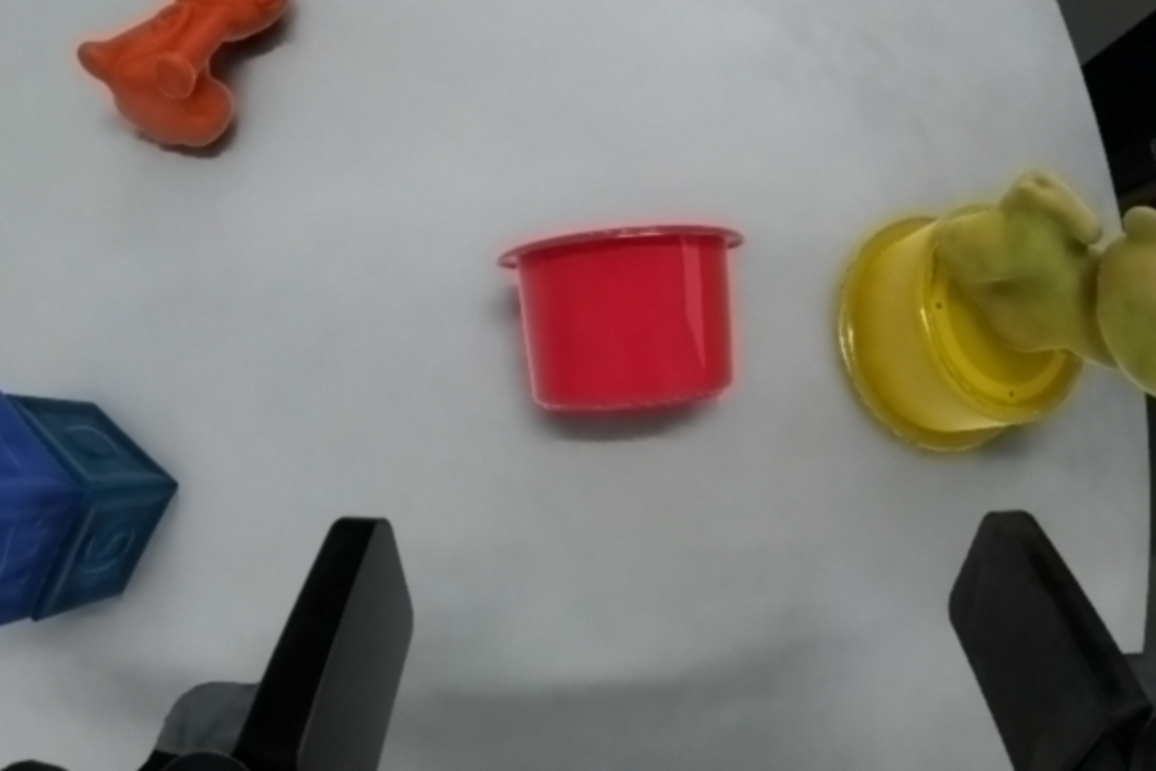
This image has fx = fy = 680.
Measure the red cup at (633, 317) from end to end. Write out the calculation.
Physical span ≈ 5.5 cm
Edge pixels: (523, 326), (731, 310)
Span in the image = √((731 − 523)² + (326 − 310)²) = 209 px
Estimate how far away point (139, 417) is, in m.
0.212
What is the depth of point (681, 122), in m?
0.223
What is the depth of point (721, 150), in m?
0.223
